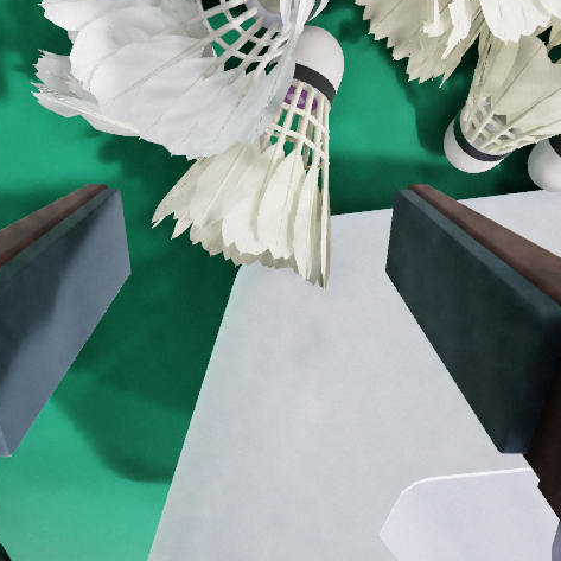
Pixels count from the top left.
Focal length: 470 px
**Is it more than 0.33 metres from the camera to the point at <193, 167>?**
no

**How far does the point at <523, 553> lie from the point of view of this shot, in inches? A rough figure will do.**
Somewhere near 14 inches.

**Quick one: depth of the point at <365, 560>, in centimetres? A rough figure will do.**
That's 10 centimetres.

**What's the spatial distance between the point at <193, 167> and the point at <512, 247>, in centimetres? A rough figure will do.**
Looks like 12 centimetres.

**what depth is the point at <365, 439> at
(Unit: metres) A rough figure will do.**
About 0.12 metres from the camera.

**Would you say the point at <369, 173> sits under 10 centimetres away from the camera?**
no

